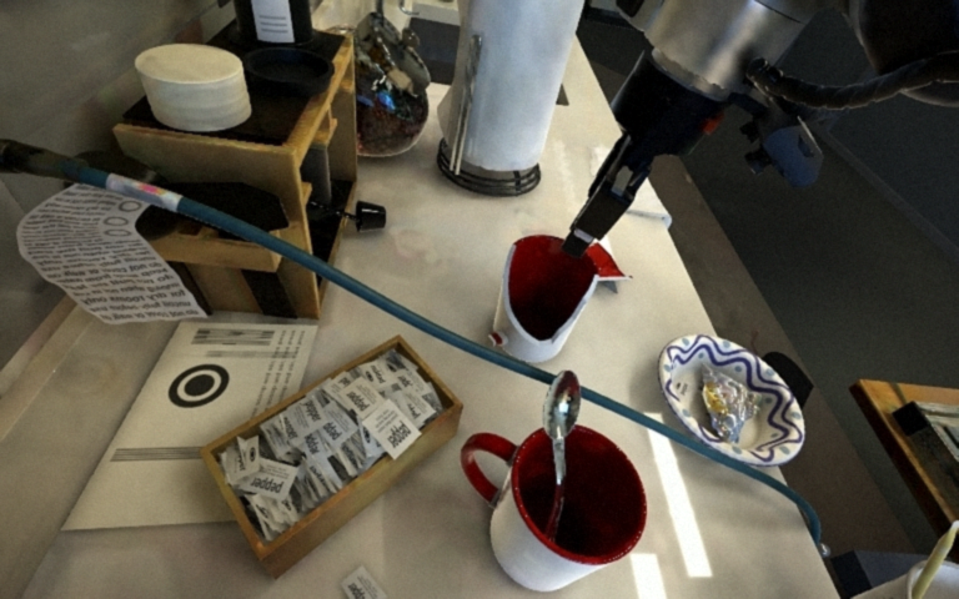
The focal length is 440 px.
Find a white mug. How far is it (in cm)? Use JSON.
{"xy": [597, 522], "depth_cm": 33.2}
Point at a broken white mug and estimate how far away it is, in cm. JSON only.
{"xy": [555, 296], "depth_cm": 49.7}
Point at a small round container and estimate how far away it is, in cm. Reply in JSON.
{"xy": [216, 84], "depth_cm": 30.2}
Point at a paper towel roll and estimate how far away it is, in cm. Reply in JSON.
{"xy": [518, 135], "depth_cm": 59.9}
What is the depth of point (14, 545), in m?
0.272
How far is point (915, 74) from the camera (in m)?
0.178
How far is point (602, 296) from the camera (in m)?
0.565
